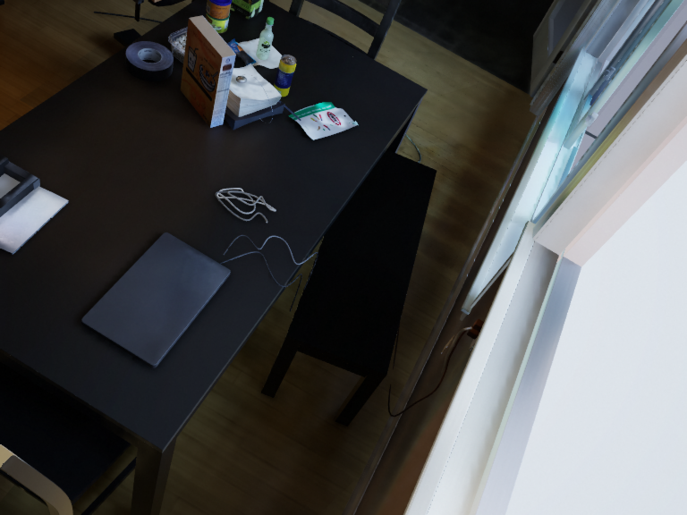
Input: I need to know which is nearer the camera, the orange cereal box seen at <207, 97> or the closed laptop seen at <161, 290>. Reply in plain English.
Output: Depth-wise, of the orange cereal box seen at <207, 97> and the closed laptop seen at <161, 290>, the nearer is the closed laptop.
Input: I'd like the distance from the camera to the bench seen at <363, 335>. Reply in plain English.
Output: Measured from the camera, the bench seen at <363, 335> is 2.22m away.
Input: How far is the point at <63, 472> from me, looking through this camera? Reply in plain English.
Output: The point at <63, 472> sits 1.69m from the camera.
